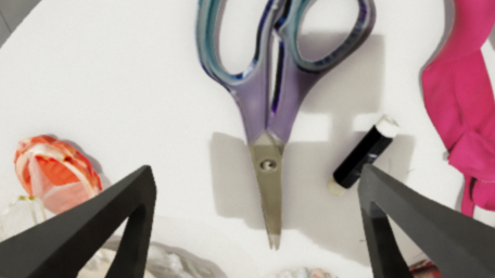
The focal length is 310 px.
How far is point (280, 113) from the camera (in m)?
0.169
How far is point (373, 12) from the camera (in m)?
0.142
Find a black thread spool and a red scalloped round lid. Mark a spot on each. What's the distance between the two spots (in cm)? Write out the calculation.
Black thread spool: pixel (363, 154), depth ≈ 18.2 cm
Red scalloped round lid: pixel (75, 169), depth ≈ 18.4 cm
Offset in the image plane ≈ 18.8 cm
Depth offset = 18.4 - 18.2 = 0.2 cm
Distance = √(offset in the image plane² + depth offset²) = √(18.8² + 0.2²) = 18.8 cm
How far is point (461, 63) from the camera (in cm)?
16.2
